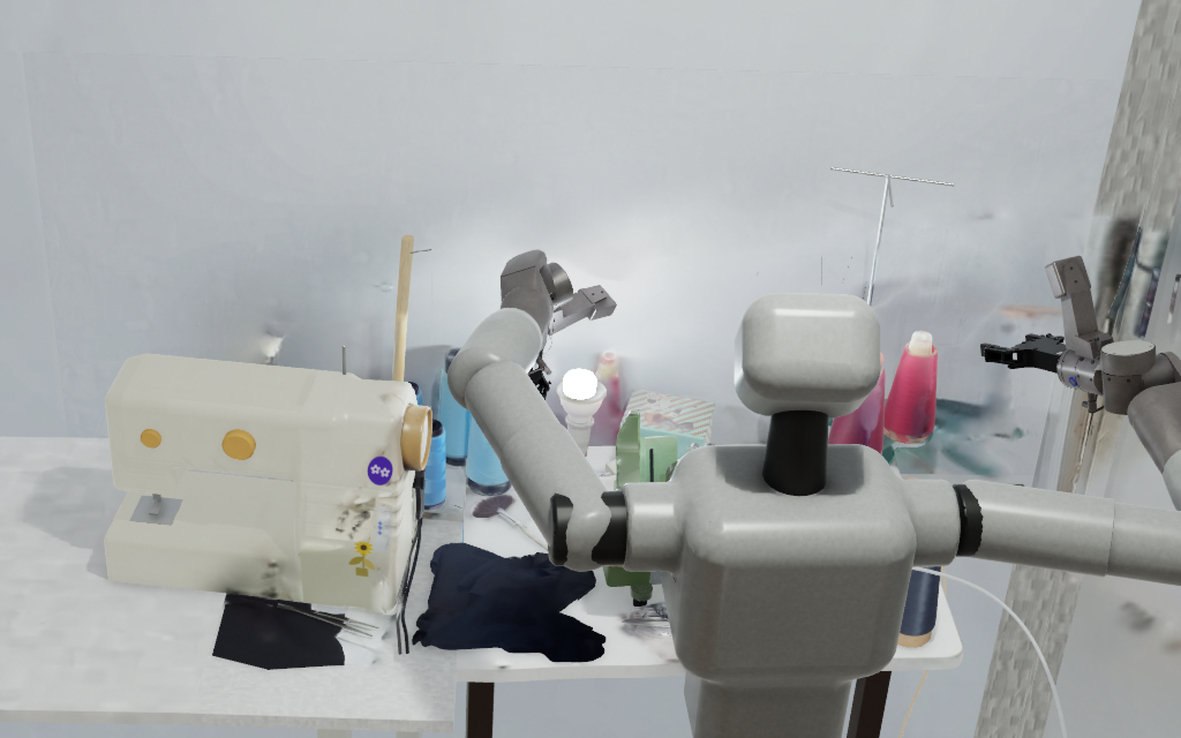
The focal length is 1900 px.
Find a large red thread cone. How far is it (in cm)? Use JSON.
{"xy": [911, 405], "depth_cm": 282.3}
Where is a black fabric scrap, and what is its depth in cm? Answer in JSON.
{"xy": [285, 641], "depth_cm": 256.7}
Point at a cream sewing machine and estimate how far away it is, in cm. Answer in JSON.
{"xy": [365, 509], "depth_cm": 254.3}
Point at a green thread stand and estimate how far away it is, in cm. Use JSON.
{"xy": [887, 182], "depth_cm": 269.1}
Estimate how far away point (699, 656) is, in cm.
212.4
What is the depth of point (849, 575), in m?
2.072
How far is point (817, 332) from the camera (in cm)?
200.4
